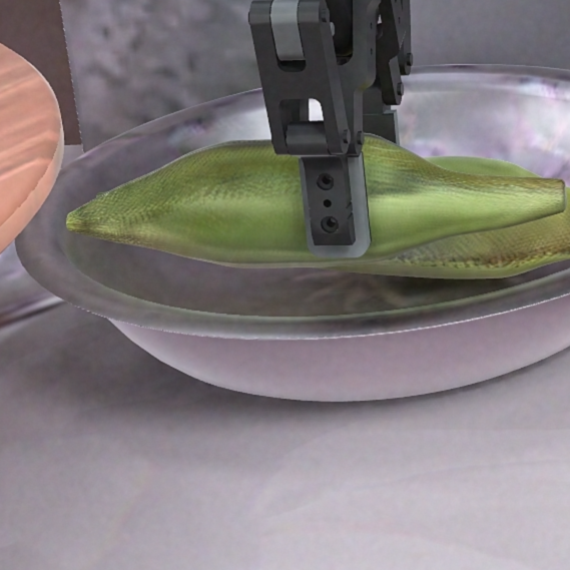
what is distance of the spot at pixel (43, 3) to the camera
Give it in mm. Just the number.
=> 2210
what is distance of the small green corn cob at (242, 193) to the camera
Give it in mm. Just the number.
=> 1024
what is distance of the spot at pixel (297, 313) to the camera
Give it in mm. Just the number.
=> 1093
